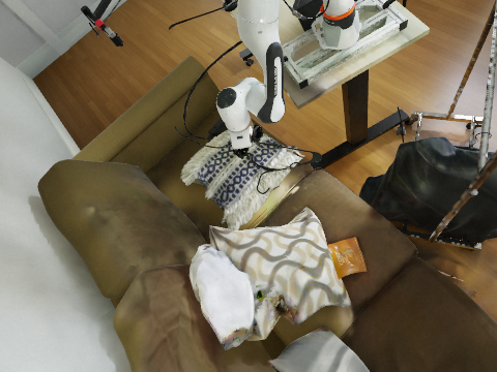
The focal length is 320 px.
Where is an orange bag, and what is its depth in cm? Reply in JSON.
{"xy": [347, 265], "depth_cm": 124.8}
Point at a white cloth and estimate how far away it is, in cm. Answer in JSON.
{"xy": [230, 287], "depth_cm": 108.3}
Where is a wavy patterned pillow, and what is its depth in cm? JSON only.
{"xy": [295, 265], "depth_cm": 112.3}
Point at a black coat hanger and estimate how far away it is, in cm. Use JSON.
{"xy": [316, 155], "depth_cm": 136.1}
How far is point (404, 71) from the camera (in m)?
2.11
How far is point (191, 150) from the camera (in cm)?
172.1
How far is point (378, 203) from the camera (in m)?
1.45
